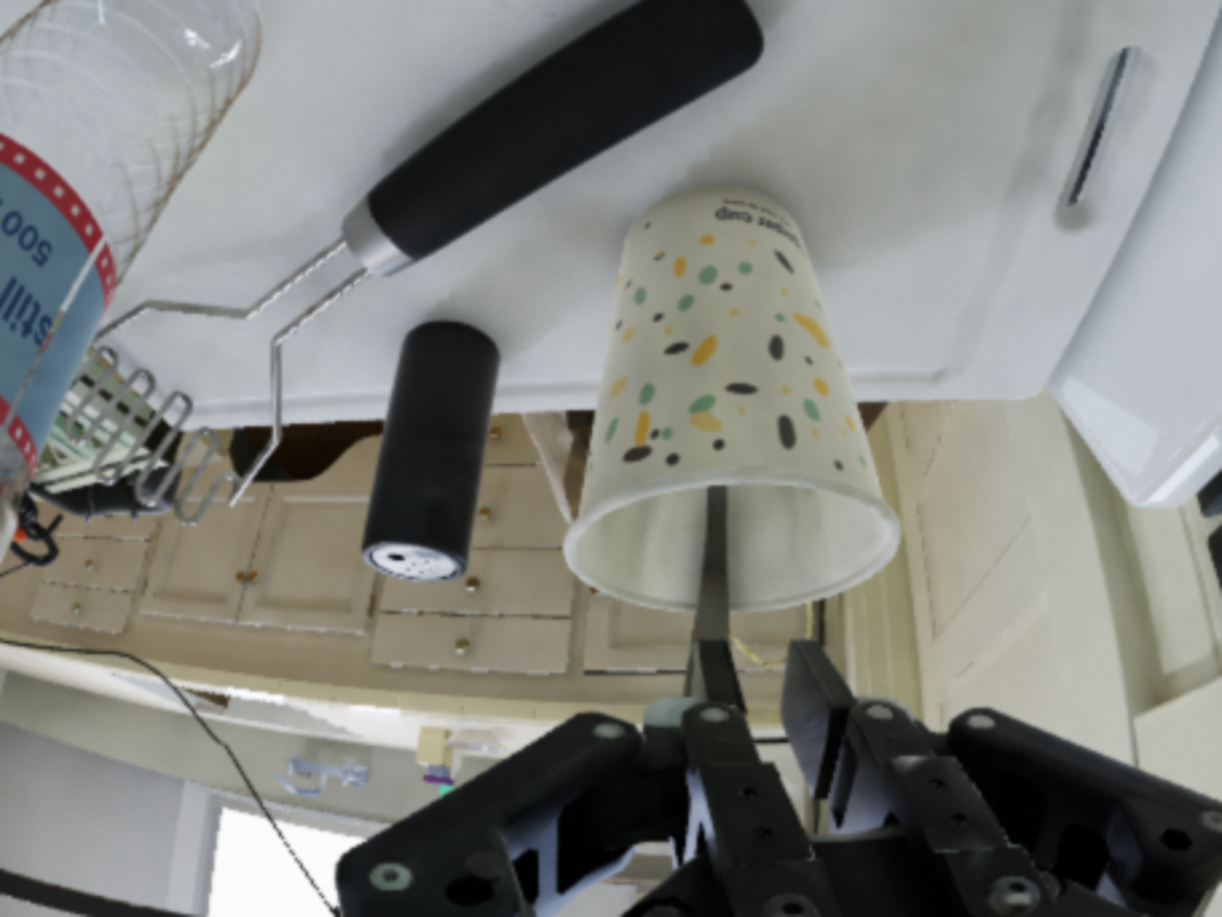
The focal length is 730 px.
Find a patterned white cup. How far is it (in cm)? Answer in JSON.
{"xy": [724, 296], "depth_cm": 18.1}
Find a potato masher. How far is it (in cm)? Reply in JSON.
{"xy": [700, 17], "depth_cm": 14.8}
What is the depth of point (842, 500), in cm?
20.5
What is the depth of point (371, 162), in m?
0.206
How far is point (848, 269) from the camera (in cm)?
24.0
